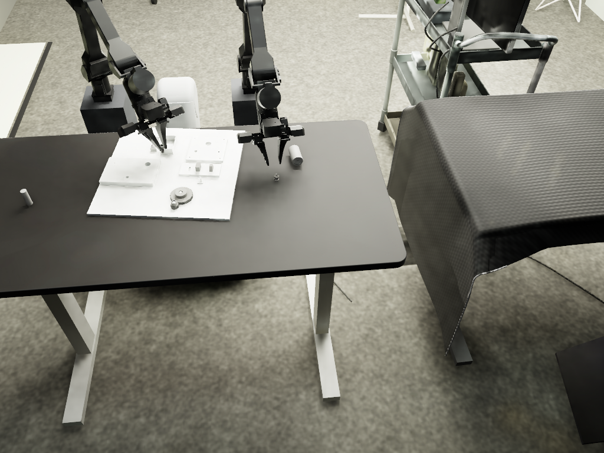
Out of point (424, 291) and point (179, 428), the one further from the camera is point (424, 291).
The distance from point (179, 428) to point (23, 348) is 2.3 feet.
From the look of it, point (208, 104) is 10.2 feet from the camera.
